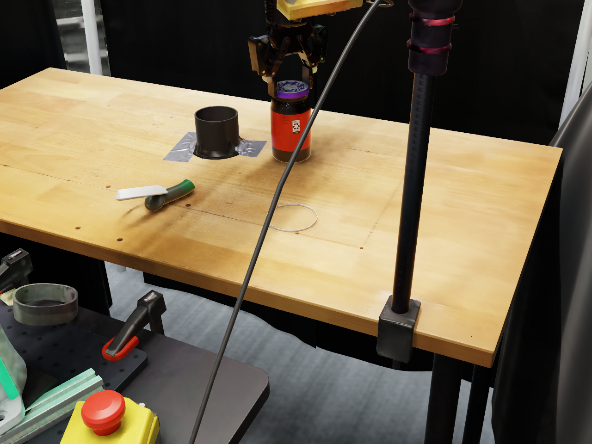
I want to know how far the black bottle holder at pixel (214, 120) is from the camera. I need it in feet. Tell me briefly.
Roughly 4.3 feet.
I want to know how far the wide ring at pixel (26, 297) is from the camera. I need it in feet. Tell me briefly.
Roughly 3.0 feet.
I want to know how far the spot at pixel (249, 226) is from the camera. I need it in feet. Tell me briefly.
Roughly 3.5 feet.
I want to know how far the spot at pixel (25, 371) is from the camera. I need it in feet. Tell me briefly.
Roughly 2.5 feet.
I want to know how far the spot at pixel (8, 111) is from the camera. I need it in feet. Tell me briefly.
Roughly 4.8 feet.
I want to know how far the spot at pixel (517, 307) is from the camera. I need it in feet. Tell me briefly.
Roughly 4.9 feet.
So how far away from us is the spot at pixel (29, 54) in this picture? I need it in feet. Answer in a sentence.
Its depth is about 5.5 feet.
